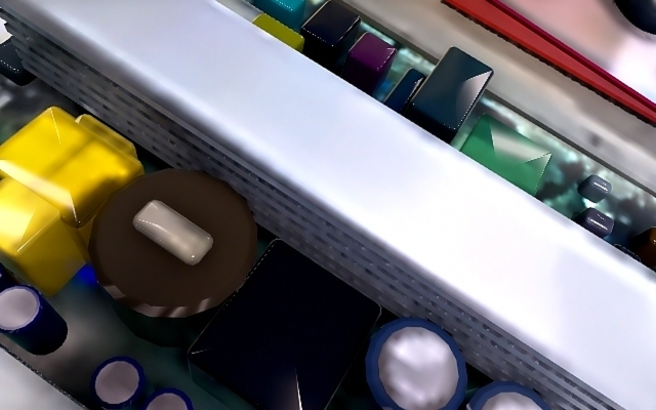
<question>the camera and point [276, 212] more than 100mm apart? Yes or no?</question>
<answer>Yes.</answer>
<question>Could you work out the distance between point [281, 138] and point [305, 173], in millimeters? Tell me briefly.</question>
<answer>Around 17mm.</answer>
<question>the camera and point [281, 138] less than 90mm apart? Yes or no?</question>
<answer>No.</answer>
